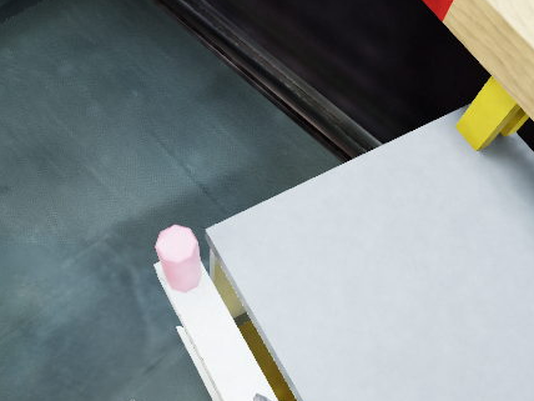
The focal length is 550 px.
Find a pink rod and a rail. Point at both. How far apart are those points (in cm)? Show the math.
Pink rod: pixel (175, 264), depth ~ 16.3 cm
Rail: pixel (515, 43), depth ~ 16.9 cm
Offset in the image plane ~ 12.5 cm
Depth offset = 16.9 - 16.3 = 0.6 cm
Distance = sqrt(offset in the image plane**2 + depth offset**2) = sqrt(12.5**2 + 0.6**2) = 12.5 cm
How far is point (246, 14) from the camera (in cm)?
41.0
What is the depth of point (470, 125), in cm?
20.3
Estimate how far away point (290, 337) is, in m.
0.176
